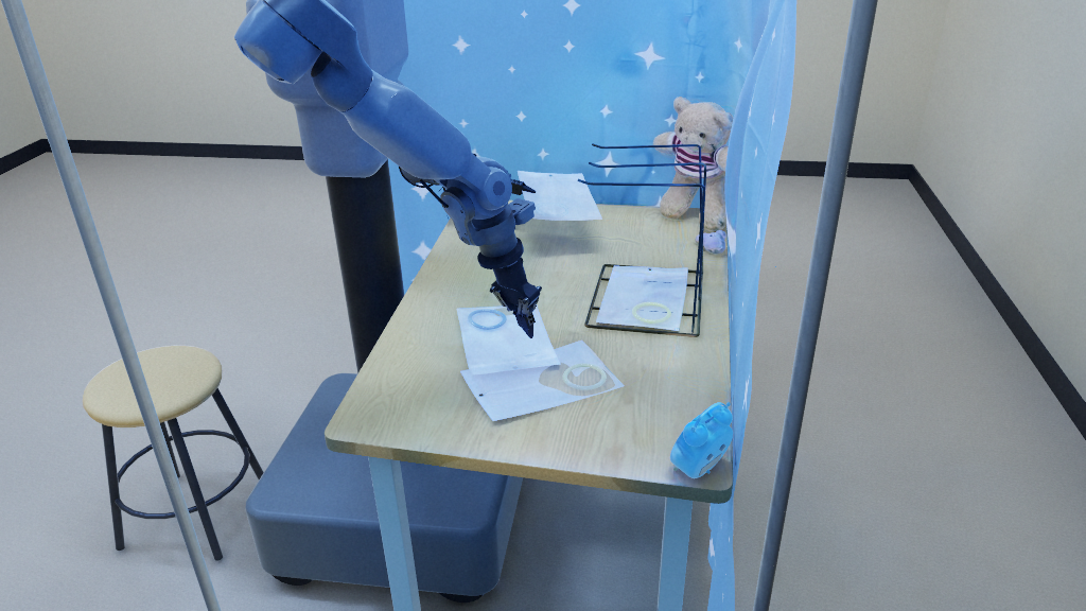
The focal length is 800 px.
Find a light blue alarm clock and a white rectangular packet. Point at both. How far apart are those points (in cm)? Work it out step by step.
Light blue alarm clock: at (688, 448), depth ≈ 112.8 cm
White rectangular packet: at (547, 389), depth ≈ 135.8 cm
Gap in the image plane ≈ 20.5 cm
Depth gap = 135.8 − 112.8 = 23.0 cm
Distance = √(gap in the image plane² + depth gap²) = √(20.5² + 23.0²) = 30.8 cm
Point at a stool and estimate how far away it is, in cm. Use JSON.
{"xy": [198, 381], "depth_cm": 191.2}
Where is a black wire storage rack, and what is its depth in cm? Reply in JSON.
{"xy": [700, 292], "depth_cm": 159.8}
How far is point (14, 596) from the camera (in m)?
1.931
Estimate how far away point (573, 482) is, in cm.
119.5
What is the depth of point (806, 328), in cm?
91.3
